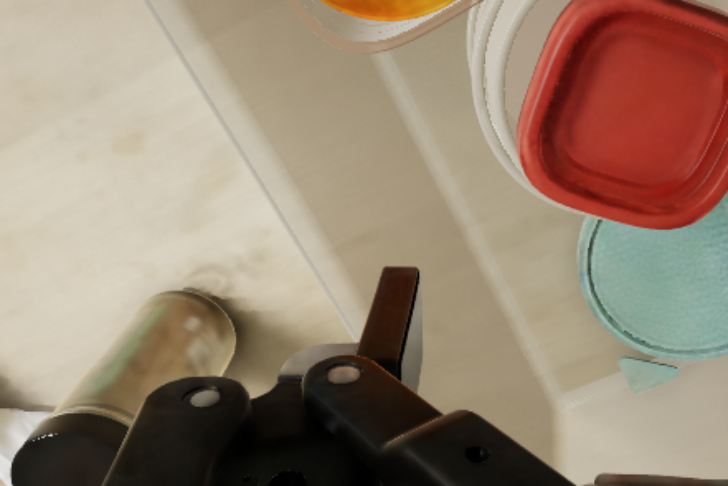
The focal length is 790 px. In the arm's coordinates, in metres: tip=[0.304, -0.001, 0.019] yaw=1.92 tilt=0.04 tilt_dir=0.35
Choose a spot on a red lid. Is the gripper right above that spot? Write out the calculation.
Red lid: at (595, 121)
Going straight down, the gripper lands at: (588, 169)
Gap right in the image ≈ 0.001 m
Gap up in the image ≈ 0.015 m
Image right, in the arm's axes = (cos(yaw), sin(yaw)) = (cos(1.92), sin(1.92)) = (-0.342, 0.940)
Image up, in the arm's axes = (-sin(yaw), cos(yaw)) = (-0.940, -0.342)
Move = gap right × image right + gap up × image up = 0.001 × (-0.342, 0.940) + 0.015 × (-0.940, -0.342) = (-0.014, -0.004) m
Goal = tip + move = (0.304, -0.001) + (-0.014, -0.004) = (0.290, -0.005) m
Distance to move = √((-0.014)² + (-0.004)²) = 0.015 m
Lined up (within 0.02 m)? 0.015 < 0.02, so yes
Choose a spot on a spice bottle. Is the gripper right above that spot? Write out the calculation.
Spice bottle: at (134, 372)
Going straight down, the gripper lands at: (588, 169)
Gap right in the image ≈ -0.164 m
Gap up in the image ≈ -0.094 m
Image right, in the arm's axes = (cos(yaw), sin(yaw)) = (cos(1.92), sin(1.92)) = (-0.342, 0.940)
Image up, in the arm's axes = (-sin(yaw), cos(yaw)) = (-0.940, -0.342)
Move = gap right × image right + gap up × image up = -0.164 × (-0.342, 0.940) + (-0.094) × (-0.940, -0.342) = (0.144, -0.122) m
Goal = tip + move = (0.304, -0.001) + (0.144, -0.122) = (0.448, -0.123) m
Distance to move = √(0.144² + (-0.122)²) = 0.189 m
Lined up (within 0.02 m)? 0.189 ≥ 0.02, so no
